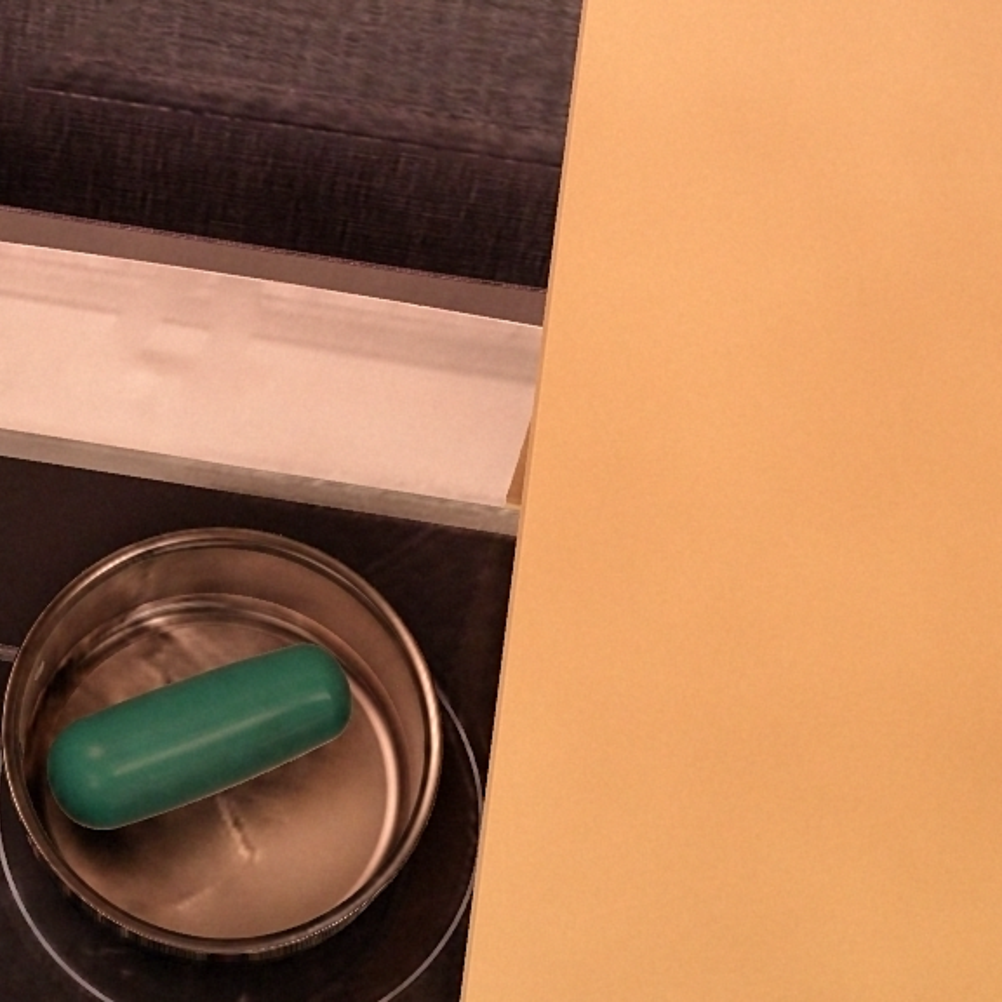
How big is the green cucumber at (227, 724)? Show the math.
Physical span ≈ 6.9 cm
Opposite edges: (52, 791), (347, 680)
Span in pixels = √((347 − 52)² + (791 − 680)²) = 315 px
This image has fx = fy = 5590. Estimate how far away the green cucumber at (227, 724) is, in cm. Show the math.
Distance from the camera = focal length × physical span ÷ span in pixels = 5590 × 6.9 ÷ 315 = 122.4 cm
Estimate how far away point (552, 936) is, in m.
0.771
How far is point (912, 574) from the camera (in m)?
0.799
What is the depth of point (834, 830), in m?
0.782
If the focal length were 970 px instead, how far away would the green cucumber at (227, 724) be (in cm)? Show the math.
Distance from the camera = focal length × physical span ÷ span in pixels = 970 × 6.9 ÷ 315 = 21.2 cm
